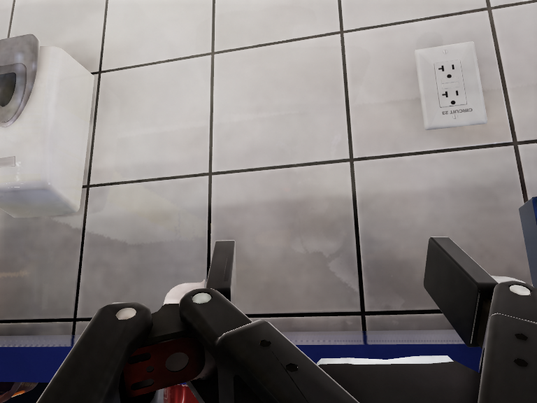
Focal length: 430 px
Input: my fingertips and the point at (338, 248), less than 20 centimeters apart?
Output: no
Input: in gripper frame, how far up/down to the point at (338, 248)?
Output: down 16.4 centimeters
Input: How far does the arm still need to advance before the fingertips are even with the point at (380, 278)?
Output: 31.9 centimeters
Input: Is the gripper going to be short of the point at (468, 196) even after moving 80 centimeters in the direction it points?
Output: no
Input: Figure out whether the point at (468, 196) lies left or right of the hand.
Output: right
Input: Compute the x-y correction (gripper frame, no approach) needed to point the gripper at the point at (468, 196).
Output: right 24.0 centimeters, then down 9.6 centimeters
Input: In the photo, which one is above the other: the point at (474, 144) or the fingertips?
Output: the point at (474, 144)
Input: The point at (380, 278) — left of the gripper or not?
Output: no
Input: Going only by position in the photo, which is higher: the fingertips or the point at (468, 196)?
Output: the point at (468, 196)
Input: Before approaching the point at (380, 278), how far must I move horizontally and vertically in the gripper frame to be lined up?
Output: right 12.9 centimeters, then down 19.1 centimeters
